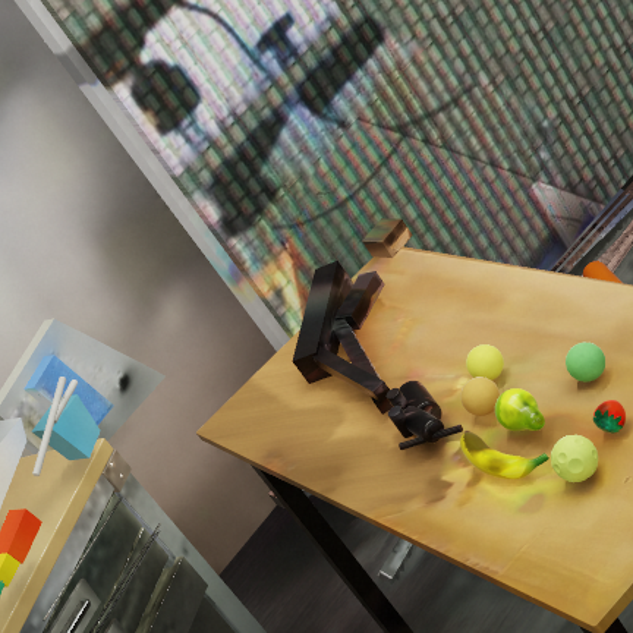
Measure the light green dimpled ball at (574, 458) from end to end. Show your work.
Real size ≈ 6.5 cm
Endpoints: (574, 435), (574, 482)
Size in the image = 482 - 435 = 47 px
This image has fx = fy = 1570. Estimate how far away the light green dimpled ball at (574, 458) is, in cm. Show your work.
Distance from the camera = focal length * real size / size in the image = 1570 * 6.5 / 47 = 217.1 cm
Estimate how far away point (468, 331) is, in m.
2.662
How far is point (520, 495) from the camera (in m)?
2.268
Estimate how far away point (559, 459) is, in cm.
219.2
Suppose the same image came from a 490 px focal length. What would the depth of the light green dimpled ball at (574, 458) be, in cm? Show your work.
Distance from the camera = focal length * real size / size in the image = 490 * 6.5 / 47 = 67.8 cm
